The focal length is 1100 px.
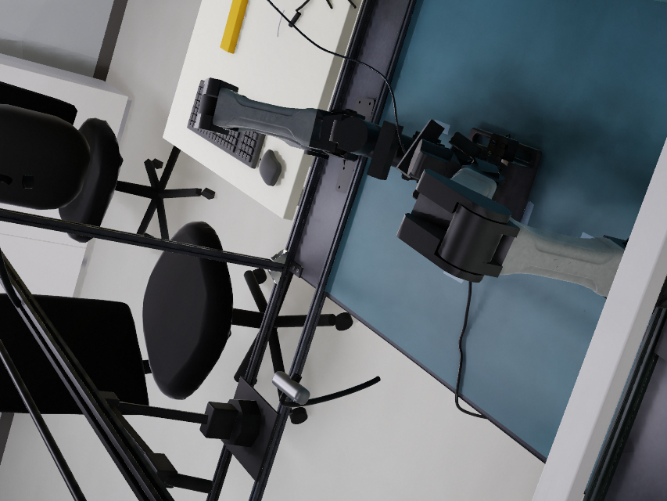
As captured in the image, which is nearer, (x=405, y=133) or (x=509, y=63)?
(x=509, y=63)

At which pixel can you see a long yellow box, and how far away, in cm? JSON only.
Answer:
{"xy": [239, 5], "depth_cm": 282.6}

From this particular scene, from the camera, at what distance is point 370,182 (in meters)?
2.204

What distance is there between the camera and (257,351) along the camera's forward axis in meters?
2.442

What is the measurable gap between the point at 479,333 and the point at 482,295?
6.4 cm

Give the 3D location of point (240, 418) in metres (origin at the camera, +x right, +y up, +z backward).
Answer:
(-0.199, -0.359, -2.349)

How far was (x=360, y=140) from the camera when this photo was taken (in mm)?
1754

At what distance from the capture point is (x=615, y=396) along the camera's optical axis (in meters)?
0.960

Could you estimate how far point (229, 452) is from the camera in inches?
98.33

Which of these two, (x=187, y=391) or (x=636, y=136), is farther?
(x=187, y=391)

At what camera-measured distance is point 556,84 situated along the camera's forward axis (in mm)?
1787

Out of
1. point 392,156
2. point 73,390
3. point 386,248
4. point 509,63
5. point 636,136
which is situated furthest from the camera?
point 386,248

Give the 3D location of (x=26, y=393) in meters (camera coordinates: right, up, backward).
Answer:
(-0.365, -0.170, -1.311)

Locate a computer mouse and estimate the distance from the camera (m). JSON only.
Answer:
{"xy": [267, 171], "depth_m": 2.521}

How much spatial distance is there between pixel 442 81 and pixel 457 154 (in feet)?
1.323

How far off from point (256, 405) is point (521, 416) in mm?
808

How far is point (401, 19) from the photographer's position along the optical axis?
85.65 inches

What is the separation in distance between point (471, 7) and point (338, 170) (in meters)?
0.480

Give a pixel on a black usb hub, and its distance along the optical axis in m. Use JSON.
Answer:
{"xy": [504, 149], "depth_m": 1.786}

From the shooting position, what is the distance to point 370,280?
2.146m
